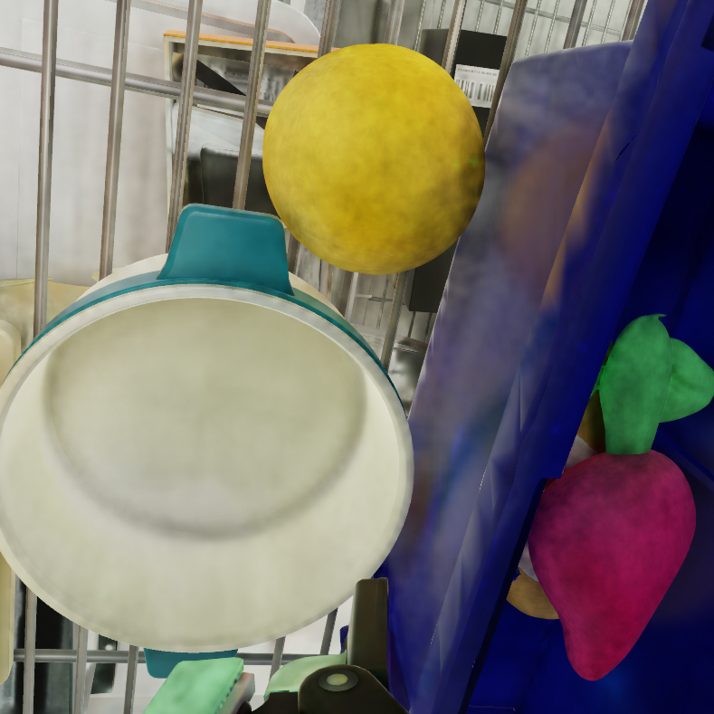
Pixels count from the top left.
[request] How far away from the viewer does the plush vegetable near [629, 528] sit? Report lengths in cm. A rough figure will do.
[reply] 23cm
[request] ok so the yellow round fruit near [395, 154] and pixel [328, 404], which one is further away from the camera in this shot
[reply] pixel [328, 404]
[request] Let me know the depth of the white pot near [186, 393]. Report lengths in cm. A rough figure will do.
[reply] 28cm
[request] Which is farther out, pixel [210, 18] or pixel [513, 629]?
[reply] pixel [210, 18]
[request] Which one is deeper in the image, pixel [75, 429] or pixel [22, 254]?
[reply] pixel [22, 254]
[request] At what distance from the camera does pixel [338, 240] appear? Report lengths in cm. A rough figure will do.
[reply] 22cm
